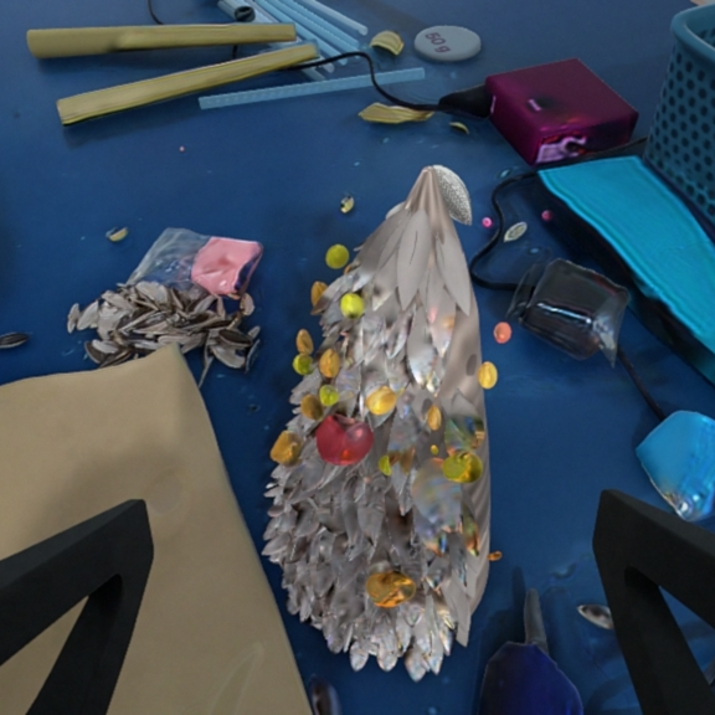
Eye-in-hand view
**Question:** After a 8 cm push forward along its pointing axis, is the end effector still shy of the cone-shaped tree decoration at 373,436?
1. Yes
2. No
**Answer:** 2

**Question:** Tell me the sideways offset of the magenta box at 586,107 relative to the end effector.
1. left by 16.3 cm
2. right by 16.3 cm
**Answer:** 2

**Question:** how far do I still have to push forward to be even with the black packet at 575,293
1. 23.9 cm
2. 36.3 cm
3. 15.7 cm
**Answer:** 1

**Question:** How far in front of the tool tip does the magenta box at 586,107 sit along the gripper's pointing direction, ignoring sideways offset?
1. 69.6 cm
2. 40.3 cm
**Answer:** 2

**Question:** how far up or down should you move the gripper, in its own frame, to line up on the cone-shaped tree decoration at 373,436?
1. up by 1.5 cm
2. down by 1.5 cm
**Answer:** 2

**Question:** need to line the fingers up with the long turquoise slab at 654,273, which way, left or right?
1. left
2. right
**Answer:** 2

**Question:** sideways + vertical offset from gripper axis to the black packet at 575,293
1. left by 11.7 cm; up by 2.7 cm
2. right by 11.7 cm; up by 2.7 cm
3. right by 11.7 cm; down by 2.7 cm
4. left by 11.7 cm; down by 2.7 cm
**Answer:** 3

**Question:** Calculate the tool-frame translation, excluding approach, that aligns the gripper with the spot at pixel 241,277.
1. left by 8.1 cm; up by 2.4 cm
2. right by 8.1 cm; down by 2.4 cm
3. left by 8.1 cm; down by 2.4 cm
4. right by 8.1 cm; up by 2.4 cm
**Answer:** 3

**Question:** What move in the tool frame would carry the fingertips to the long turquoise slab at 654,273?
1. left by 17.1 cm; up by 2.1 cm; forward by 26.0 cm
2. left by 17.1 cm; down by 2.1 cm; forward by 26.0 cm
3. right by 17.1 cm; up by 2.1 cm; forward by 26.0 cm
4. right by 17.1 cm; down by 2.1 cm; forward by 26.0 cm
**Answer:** 4

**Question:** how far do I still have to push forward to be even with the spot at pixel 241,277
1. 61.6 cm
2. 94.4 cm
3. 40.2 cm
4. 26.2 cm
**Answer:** 4

